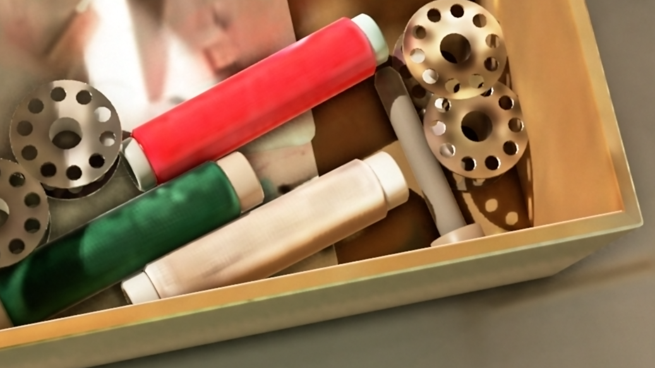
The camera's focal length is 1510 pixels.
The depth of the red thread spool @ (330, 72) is 28.8 centimeters.
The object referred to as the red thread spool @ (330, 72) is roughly 5.6 centimeters long.
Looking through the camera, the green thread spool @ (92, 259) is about 27.5 centimeters away.
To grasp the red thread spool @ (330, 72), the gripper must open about 1.3 centimeters.
